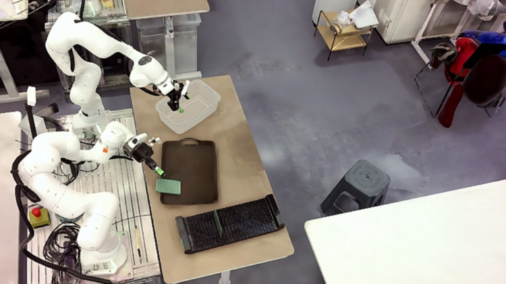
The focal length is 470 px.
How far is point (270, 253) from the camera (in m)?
2.137
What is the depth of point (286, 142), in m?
3.704
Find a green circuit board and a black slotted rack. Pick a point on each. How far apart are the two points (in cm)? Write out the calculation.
Green circuit board: pixel (176, 185), depth ≈ 230.5 cm
Black slotted rack: pixel (271, 209), depth ≈ 223.2 cm
Difference across the image ≈ 48.2 cm
Depth difference = 230.5 - 223.2 = 7.3 cm
Total distance = √(difference across the image² + depth difference²) = √(48.2² + 7.3²) = 48.7 cm
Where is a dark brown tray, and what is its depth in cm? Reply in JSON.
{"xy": [179, 160], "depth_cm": 241.2}
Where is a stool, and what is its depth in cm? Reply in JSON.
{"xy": [369, 195], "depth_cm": 293.5}
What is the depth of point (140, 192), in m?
2.432
